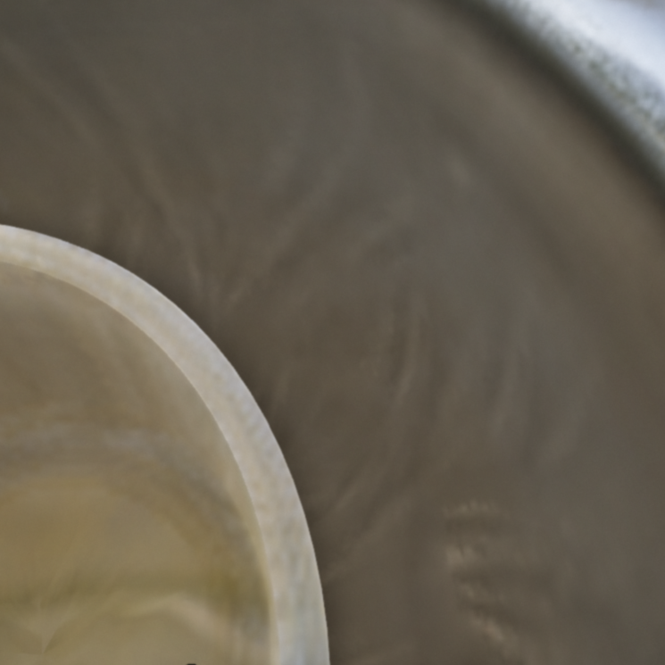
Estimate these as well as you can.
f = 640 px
- What distance is the surface at <361, 588> from the camera at (inches)?
= 4.0
- Tell me how far into the scene the surface at <466, 66> sits, measured from the camera. Answer in inches.
= 2.4
- Which is closer to the camera if you compare the surface at <258, 369> and the surface at <201, 58>?
= surface at <201, 58>
- How far into the scene is the surface at <494, 610>, counting from the camera (inches)?
= 3.3
- Judging from the image, how far is the surface at <258, 369> from the surface at <466, 66> (inches)?
= 2.7
- Camera distance of the surface at <342, 368> (inches)?
= 4.1
- How far away from the viewer does the surface at <153, 85> sit (inches)?
= 3.9
- Between the surface at <201, 58> and the surface at <153, 85>, what's the distance (inches)?
= 0.5
